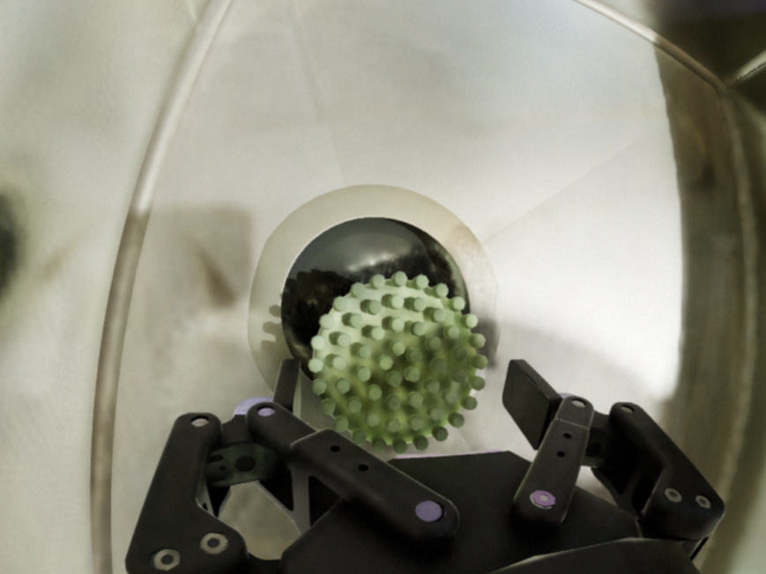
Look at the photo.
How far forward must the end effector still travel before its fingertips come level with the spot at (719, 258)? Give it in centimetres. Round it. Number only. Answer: 2
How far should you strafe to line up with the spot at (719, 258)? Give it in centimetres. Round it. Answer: right 22
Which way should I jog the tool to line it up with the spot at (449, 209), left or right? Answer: right
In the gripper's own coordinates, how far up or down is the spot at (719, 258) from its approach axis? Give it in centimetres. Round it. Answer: up 6
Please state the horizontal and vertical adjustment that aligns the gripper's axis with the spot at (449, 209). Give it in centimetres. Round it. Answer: right 2 and up 7
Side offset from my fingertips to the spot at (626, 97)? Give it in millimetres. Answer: right 157
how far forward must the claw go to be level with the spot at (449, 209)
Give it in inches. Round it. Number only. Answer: 1
